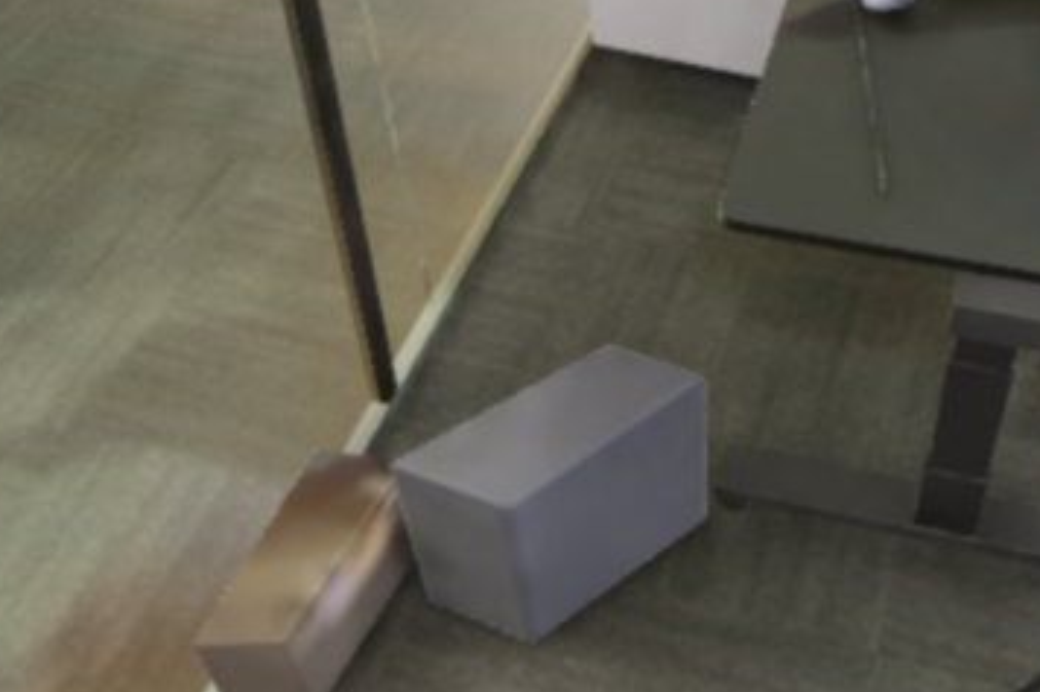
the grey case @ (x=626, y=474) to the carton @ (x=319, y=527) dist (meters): 0.39
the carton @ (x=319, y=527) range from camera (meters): 1.68
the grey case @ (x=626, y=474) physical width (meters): 0.42
